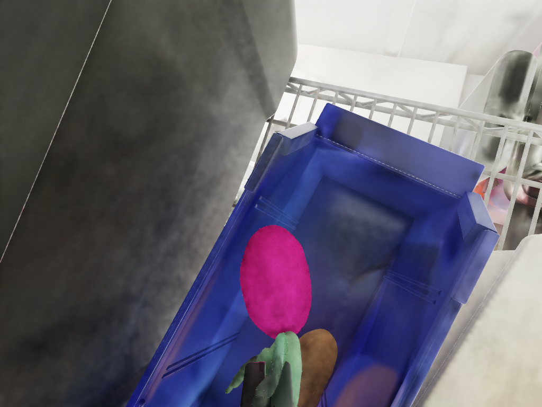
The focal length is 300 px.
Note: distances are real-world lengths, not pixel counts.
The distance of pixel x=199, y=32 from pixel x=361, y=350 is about 245 mm.
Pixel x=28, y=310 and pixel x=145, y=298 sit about 91 mm from each other.
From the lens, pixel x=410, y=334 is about 174 mm away.
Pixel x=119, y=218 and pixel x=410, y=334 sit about 171 mm from each other.
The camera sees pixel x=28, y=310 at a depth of 116 mm.
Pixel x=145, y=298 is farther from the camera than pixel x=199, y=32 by 48 mm.
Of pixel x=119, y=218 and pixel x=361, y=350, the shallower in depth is pixel x=119, y=218.
